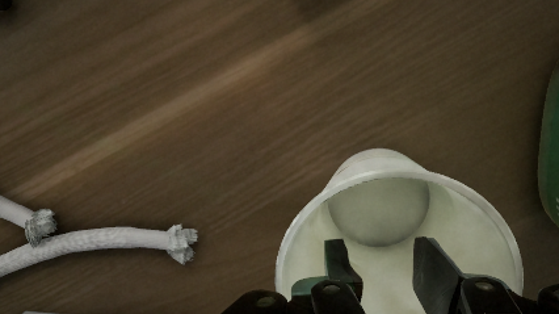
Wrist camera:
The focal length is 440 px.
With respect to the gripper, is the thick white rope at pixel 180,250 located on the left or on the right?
left
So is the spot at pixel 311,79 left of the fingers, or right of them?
left
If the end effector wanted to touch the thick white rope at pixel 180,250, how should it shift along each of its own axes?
102 mm to the left, 38 mm down, 97 mm forward
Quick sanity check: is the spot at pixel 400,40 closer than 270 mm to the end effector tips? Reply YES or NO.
YES
